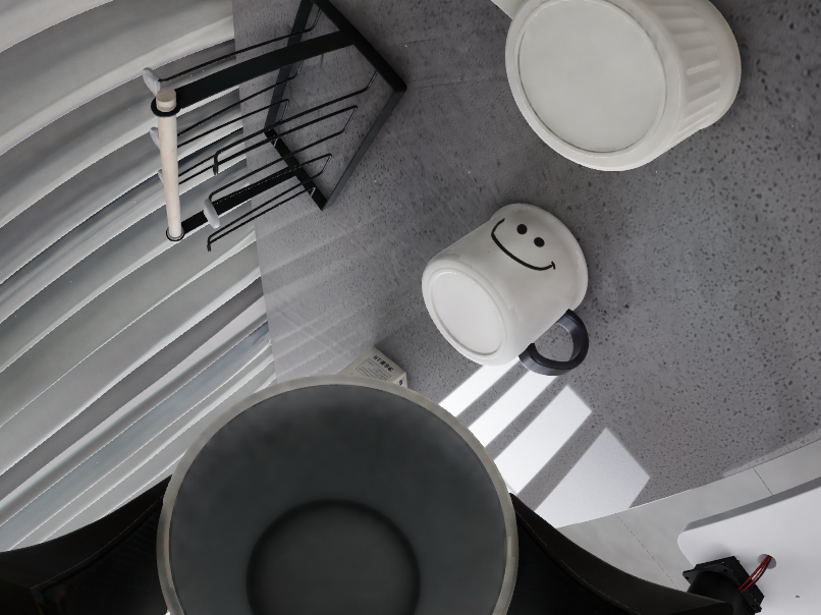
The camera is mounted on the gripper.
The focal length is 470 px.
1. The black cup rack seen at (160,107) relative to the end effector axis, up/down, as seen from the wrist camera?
16.1 cm up
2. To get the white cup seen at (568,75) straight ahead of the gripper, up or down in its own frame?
up
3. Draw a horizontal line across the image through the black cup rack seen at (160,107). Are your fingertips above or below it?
below
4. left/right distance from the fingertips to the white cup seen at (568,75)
8.1 cm right
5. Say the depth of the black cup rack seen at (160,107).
about 25.6 cm
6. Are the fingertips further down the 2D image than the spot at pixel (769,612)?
no
